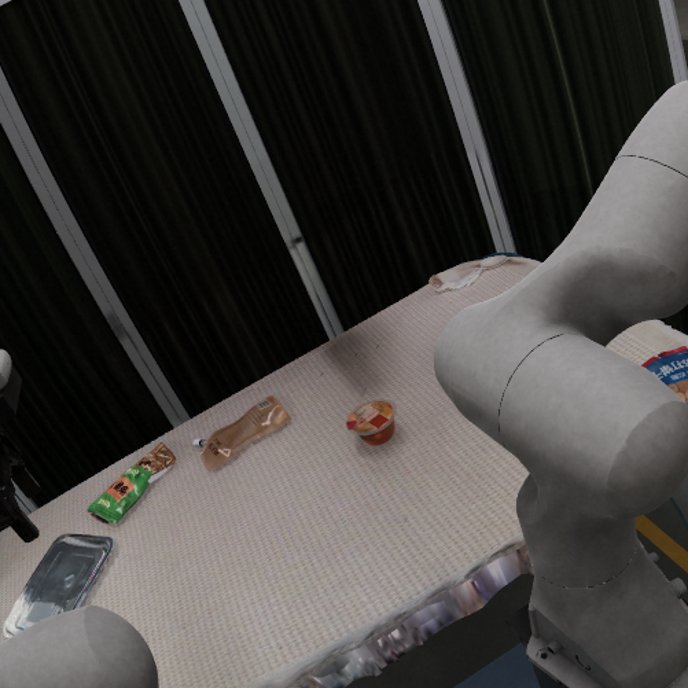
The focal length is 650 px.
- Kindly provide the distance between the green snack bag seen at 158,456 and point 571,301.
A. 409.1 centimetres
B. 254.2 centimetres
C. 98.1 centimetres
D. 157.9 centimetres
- C
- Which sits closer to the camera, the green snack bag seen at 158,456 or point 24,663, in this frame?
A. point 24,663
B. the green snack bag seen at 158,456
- A
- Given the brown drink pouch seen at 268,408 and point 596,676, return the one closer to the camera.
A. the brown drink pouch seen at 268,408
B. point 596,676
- B
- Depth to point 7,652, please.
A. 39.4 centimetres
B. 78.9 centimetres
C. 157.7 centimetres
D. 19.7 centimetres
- A
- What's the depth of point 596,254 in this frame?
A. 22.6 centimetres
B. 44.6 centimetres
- B
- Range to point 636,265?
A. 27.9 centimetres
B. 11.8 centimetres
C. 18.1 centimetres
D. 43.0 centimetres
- D
